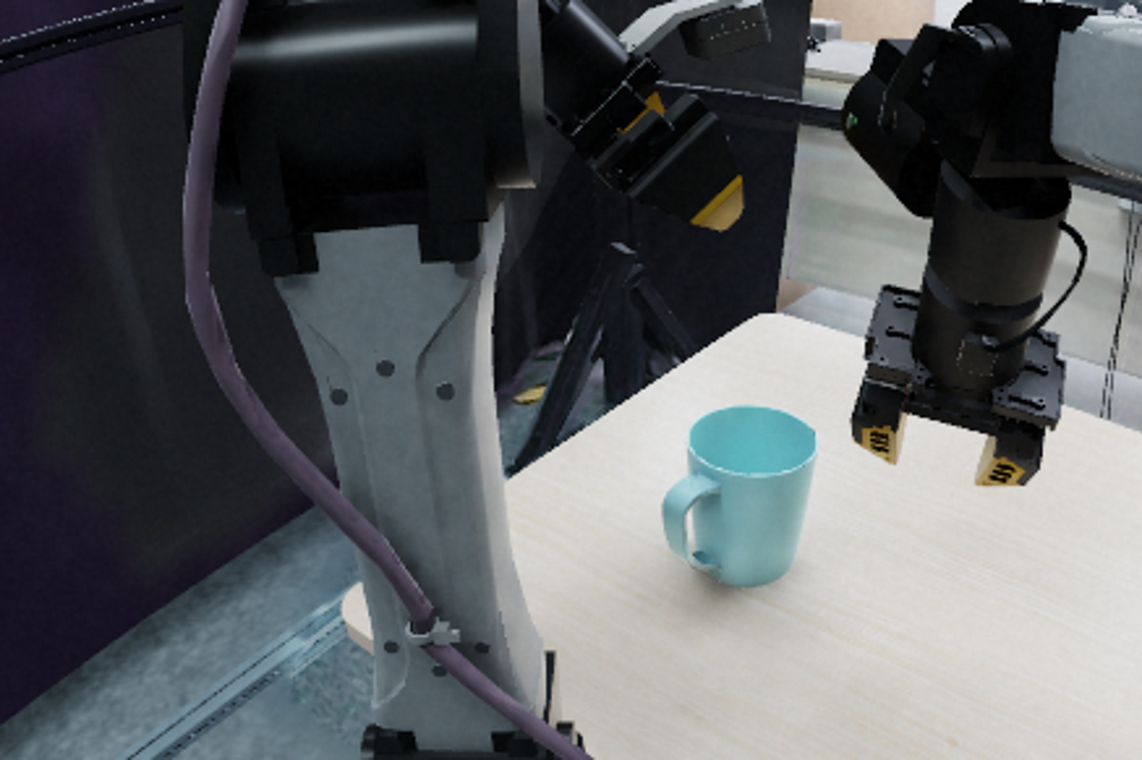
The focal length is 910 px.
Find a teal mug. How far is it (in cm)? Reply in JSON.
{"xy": [756, 481], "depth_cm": 56.5}
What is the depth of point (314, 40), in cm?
20.1
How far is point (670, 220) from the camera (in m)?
1.958
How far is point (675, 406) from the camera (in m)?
0.831
